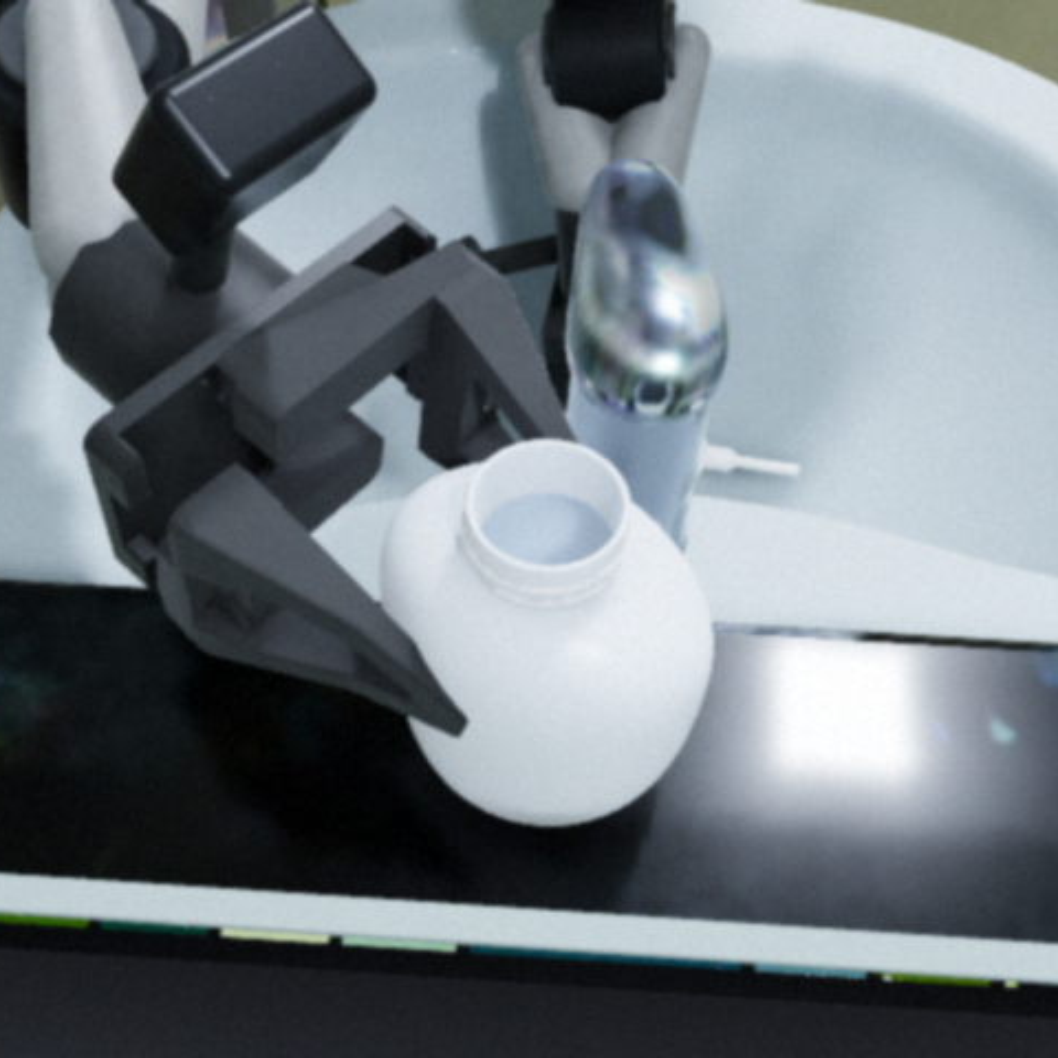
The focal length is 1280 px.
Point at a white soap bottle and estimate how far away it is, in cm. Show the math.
Location: (565, 580)
Opposite edges: (436, 679), (694, 575)
Size in pixels = √((694 − 436)² + (679 − 575)²) = 278 px
True size ≈ 6.2 cm
Depth = focal length × true size ÷ size in pixels = 1280 × 6.2 ÷ 278 = 28.5 cm
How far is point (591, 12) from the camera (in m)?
0.55
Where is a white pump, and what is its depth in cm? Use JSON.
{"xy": [713, 455], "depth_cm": 66.3}
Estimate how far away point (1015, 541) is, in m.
0.59
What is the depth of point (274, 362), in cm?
29.5
